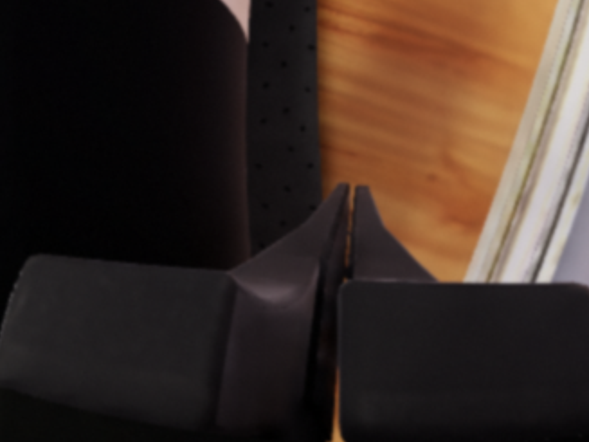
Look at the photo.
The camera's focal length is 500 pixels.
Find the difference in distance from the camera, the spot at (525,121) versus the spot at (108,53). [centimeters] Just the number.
20.5
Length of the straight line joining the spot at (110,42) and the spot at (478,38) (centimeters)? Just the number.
21.6
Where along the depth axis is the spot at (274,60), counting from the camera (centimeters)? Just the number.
24.8
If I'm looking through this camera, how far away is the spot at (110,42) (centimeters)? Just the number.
7.9
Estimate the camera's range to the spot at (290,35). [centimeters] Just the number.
24.5
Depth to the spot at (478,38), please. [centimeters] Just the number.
23.9
